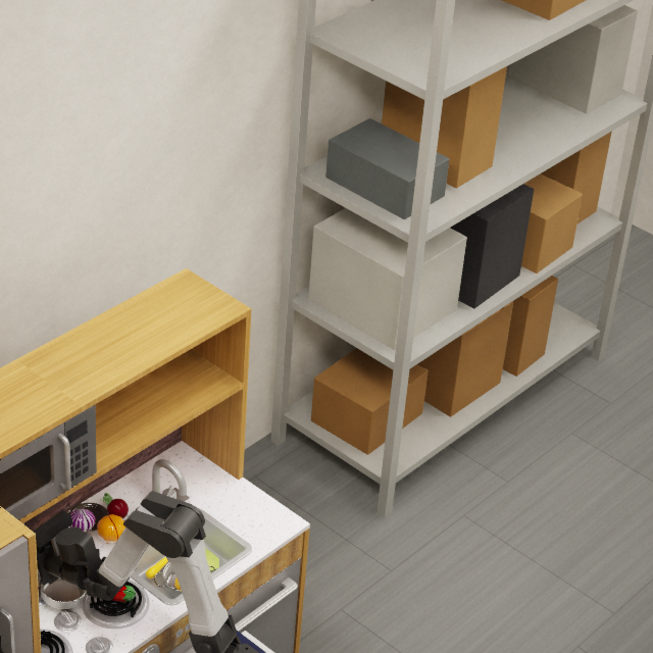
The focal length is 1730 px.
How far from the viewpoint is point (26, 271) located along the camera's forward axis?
12.498 ft

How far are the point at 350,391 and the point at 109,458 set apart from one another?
1248 mm

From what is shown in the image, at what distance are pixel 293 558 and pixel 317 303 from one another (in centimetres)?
91.8

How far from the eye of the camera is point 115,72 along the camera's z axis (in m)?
3.732

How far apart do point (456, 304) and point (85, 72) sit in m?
1.340

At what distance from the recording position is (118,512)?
3769 mm

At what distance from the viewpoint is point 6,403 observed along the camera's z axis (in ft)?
10.970

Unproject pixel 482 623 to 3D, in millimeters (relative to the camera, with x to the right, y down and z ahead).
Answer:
(395, 755, 4381)

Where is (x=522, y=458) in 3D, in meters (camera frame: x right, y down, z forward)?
(0.557, 0.375, 4.898)

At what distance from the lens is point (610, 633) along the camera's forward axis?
438.6cm

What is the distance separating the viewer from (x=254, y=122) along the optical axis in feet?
13.737

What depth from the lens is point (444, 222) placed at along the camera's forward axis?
4.203 m

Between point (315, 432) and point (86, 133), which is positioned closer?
point (86, 133)

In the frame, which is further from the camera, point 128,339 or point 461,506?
point 461,506

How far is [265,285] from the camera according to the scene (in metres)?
4.548

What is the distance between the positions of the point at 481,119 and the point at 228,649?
1.551 meters

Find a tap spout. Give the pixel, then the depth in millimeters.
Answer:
[155,471], 3720 millimeters

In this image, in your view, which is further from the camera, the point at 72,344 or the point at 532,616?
the point at 532,616
